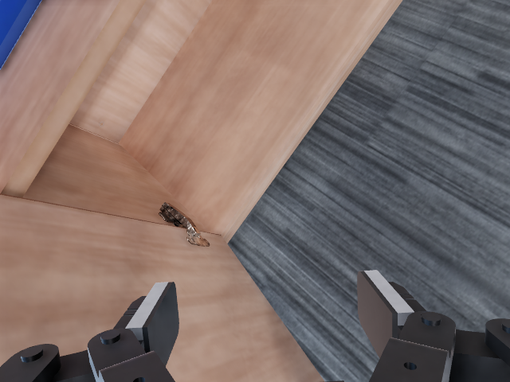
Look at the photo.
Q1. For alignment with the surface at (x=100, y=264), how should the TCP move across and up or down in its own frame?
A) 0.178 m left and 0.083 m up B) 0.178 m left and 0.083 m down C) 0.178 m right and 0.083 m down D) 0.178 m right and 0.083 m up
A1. B) 0.178 m left and 0.083 m down

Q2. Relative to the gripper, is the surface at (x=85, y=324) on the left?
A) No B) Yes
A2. B) Yes

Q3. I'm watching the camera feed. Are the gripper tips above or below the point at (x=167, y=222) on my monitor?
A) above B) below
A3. B) below

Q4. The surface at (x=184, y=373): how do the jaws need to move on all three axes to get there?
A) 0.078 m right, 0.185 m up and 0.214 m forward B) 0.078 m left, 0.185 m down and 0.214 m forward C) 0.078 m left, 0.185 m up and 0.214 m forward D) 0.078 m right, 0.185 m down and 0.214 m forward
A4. B) 0.078 m left, 0.185 m down and 0.214 m forward

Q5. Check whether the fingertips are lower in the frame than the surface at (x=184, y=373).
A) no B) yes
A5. A) no

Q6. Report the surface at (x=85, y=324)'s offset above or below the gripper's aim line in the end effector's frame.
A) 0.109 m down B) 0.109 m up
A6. A) 0.109 m down

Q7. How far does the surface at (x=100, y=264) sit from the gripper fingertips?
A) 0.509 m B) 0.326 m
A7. B) 0.326 m

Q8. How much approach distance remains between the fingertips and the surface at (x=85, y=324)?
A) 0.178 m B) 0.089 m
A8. A) 0.178 m

